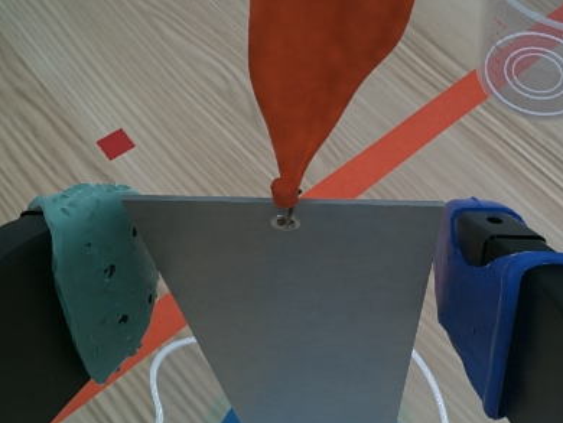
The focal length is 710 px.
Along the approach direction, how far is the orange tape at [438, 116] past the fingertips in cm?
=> Around 25.7 centimeters
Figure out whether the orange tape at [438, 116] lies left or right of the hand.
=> Right
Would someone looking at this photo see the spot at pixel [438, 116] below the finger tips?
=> No
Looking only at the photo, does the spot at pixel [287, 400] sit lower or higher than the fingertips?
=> Lower
